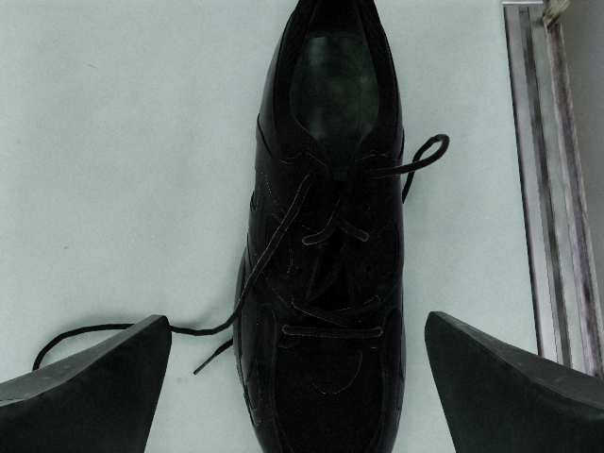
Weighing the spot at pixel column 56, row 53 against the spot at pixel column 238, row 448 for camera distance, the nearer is the spot at pixel column 238, row 448.
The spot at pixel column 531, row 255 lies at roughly 0.317 m from the camera.
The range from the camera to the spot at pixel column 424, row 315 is 0.295 m.
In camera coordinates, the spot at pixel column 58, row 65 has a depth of 0.338 m.
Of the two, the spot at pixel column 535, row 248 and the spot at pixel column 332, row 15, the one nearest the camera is the spot at pixel column 332, row 15.
